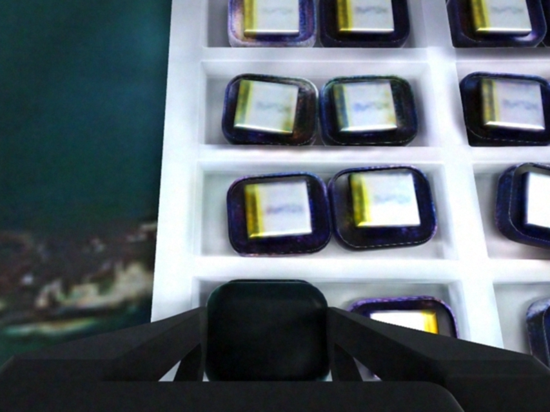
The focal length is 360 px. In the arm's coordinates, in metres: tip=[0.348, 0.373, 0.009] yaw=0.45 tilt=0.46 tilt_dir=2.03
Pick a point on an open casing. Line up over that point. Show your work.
Open casing: pixel (287, 209)
Spot straight below the gripper: (266, 320)
Error right in the image ≈ 0.010 m
Error up in the image ≈ 0.048 m
Image right, in the arm's axes = (cos(yaw), sin(yaw)) = (cos(0.45), sin(0.45)) = (0.900, 0.435)
Image up, in the arm's axes = (-sin(yaw), cos(yaw)) = (-0.435, 0.900)
Move = error right × image right + error up × image up = 0.010 × (0.900, 0.435) + 0.048 × (-0.435, 0.900) = (-0.012, 0.048) m
Target = tip + move = (0.348, 0.373) + (-0.012, 0.048) = (0.336, 0.421) m
Distance to move = √((-0.012)² + 0.048²) = 0.049 m
Lined up before the move (within 0.02 m)? 0.049 ≥ 0.02, so no
